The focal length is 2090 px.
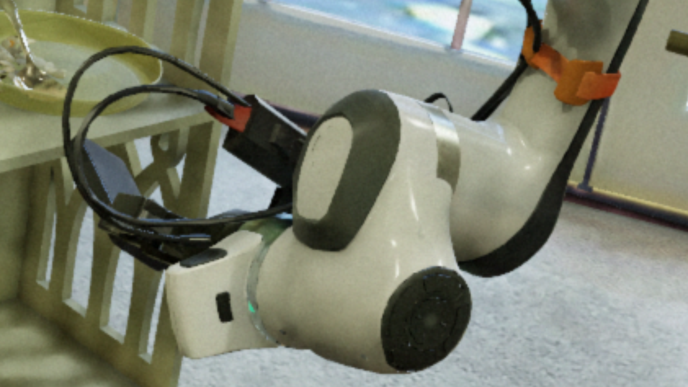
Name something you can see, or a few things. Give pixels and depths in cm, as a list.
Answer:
- metal spoon (28, 75): 181.9 cm

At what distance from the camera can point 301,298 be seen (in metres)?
1.342

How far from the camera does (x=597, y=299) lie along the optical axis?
340.3 centimetres

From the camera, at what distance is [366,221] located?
1320 millimetres

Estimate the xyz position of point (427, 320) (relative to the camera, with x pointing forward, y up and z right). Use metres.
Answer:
(1.308, -0.079, 0.052)

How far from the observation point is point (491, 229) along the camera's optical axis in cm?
137.7

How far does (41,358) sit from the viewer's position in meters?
2.019

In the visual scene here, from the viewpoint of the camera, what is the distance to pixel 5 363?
1999 mm

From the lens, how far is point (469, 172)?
4.443 ft

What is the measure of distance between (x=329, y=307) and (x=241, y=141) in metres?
0.155

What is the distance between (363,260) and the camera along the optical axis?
4.304 feet

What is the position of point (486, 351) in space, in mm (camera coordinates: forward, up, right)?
(3185, -239, 214)
